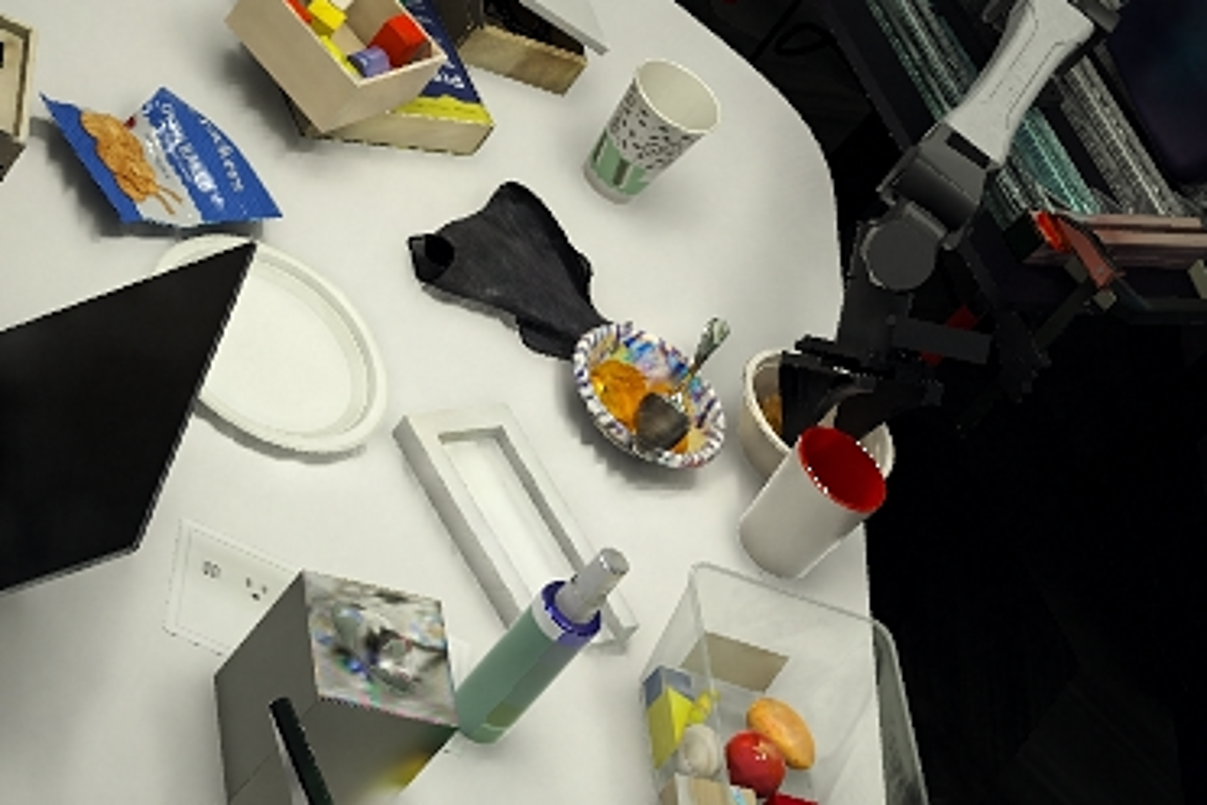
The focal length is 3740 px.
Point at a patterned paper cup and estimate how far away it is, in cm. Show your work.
Location: (686, 105)
Edge pixels: (615, 204), (690, 73)
Span in the image = sqrt((690 - 615)^2 + (204 - 73)^2) = 151 px
True span ≈ 13.5 cm
Distance = focal length * true span / span in the image = 3740 * 13.5 / 151 = 334.4 cm
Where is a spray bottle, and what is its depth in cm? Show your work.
Location: (494, 705)
Edge pixels: (516, 621), (567, 667)
Span in the image = sqrt((567 - 516)^2 + (667 - 621)^2) = 69 px
True span ≈ 5.1 cm
Distance = focal length * true span / span in the image = 3740 * 5.1 / 69 = 276.4 cm
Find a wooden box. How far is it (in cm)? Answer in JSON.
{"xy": [274, 21], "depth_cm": 309.3}
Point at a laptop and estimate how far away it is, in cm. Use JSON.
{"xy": [108, 449], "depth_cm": 253.4}
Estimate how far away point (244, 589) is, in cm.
274.8
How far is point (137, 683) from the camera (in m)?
2.62
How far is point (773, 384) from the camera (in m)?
3.27
